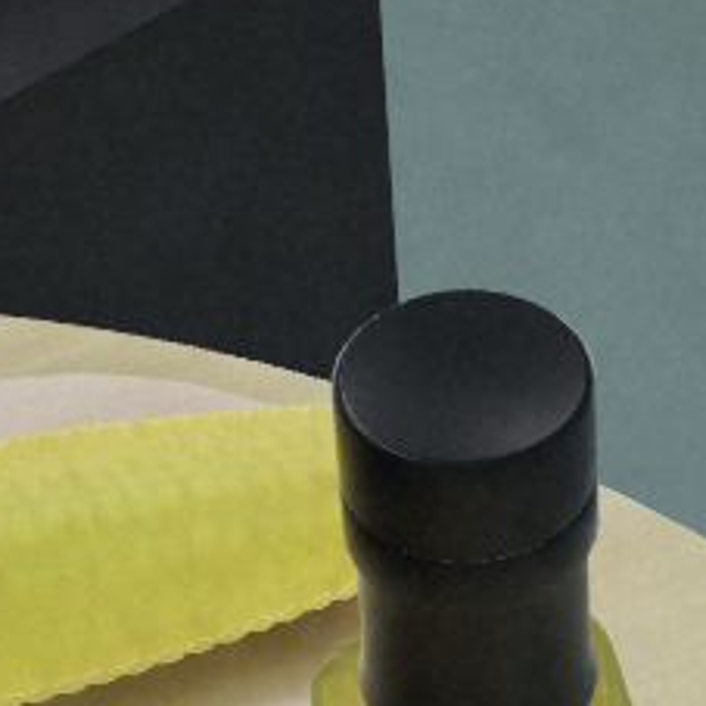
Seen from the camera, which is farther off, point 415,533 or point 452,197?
point 452,197
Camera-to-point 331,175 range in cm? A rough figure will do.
approximately 104 cm
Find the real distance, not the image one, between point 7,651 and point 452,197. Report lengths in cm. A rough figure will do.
approximately 121 cm
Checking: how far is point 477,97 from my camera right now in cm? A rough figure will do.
approximately 205 cm
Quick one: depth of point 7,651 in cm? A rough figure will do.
approximately 81 cm
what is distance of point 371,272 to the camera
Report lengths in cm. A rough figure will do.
approximately 107 cm
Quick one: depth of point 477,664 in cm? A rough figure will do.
approximately 62 cm
